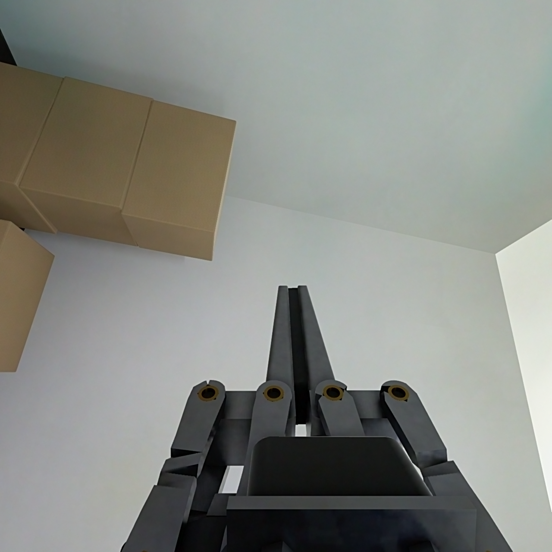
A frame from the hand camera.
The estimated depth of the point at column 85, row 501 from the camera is 1.49 m.
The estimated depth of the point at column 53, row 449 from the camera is 1.55 m.
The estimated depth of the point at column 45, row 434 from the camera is 1.56 m.
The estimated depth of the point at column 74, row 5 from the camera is 1.38 m.
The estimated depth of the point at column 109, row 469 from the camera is 1.56 m.
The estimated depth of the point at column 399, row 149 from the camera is 1.86 m.
